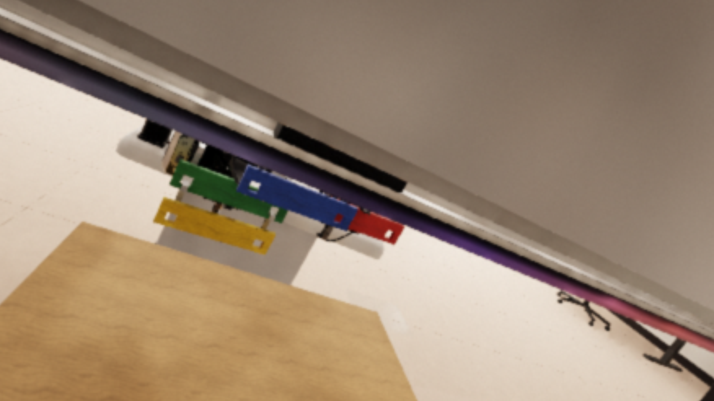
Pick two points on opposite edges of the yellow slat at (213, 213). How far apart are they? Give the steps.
True size ≈ 15.8 cm
Endpoints: (163, 199), (275, 232)
Apparent size = √((275 - 163)² + (232 - 199)²) = 117 px
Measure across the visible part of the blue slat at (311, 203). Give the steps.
True size ≈ 15.8 cm
Endpoints: (243, 176), (352, 220)
Apparent size = √((352 - 243)² + (220 - 176)²) = 118 px
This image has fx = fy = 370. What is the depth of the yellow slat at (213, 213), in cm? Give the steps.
Depth = focal length · true size / apparent size = 370 · 15.8 / 117 = 50.0 cm
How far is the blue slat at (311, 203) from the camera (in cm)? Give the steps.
Depth = focal length · true size / apparent size = 370 · 15.8 / 118 = 49.5 cm
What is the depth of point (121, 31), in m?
0.289
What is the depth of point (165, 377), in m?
0.464
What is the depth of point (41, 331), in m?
0.441
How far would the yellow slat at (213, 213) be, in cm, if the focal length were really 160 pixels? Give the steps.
Depth = focal length · true size / apparent size = 160 · 15.8 / 117 = 21.6 cm
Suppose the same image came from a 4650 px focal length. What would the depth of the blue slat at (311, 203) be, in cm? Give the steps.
Depth = focal length · true size / apparent size = 4650 · 15.8 / 118 = 622.6 cm
